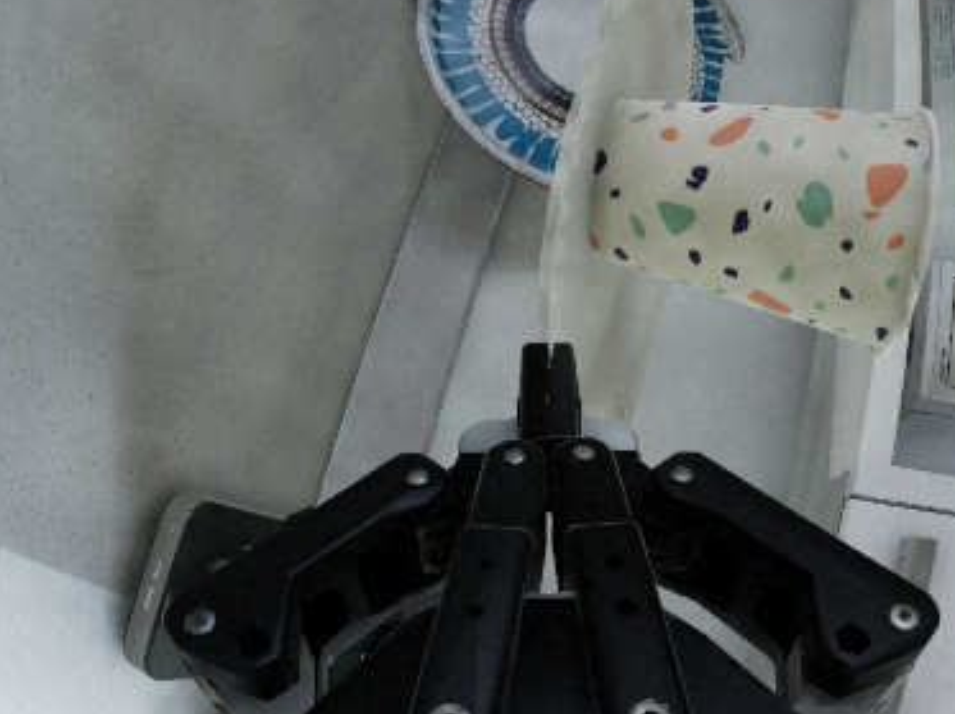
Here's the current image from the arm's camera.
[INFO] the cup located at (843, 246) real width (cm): 6.9
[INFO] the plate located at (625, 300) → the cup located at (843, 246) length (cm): 13.3
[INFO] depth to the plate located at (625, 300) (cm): 32.6
